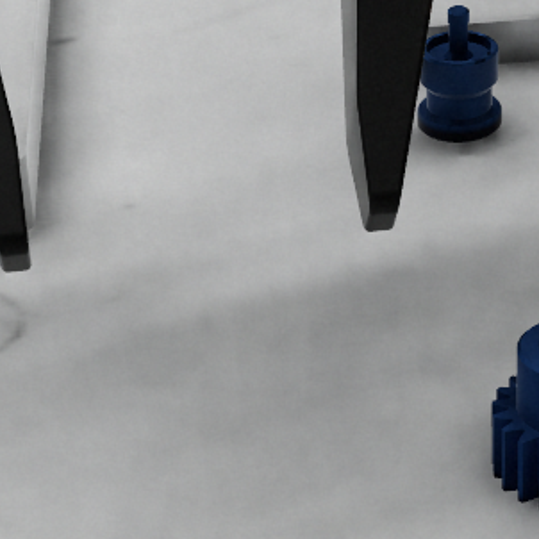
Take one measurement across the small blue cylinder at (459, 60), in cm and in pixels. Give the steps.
Real span: about 2.3 cm
Endpoints: (459, 5), (459, 142)
Apparent span = 142 - 5 = 137 px
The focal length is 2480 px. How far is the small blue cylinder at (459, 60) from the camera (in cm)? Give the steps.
Distance from the camera = focal length * real span / apparent span = 2480 * 2.3 / 137 = 41.6 cm
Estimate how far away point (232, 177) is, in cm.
42.3
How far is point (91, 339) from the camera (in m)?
0.385
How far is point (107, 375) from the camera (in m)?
0.376
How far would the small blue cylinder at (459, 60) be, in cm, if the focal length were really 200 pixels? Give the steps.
Distance from the camera = focal length * real span / apparent span = 200 * 2.3 / 137 = 3.4 cm
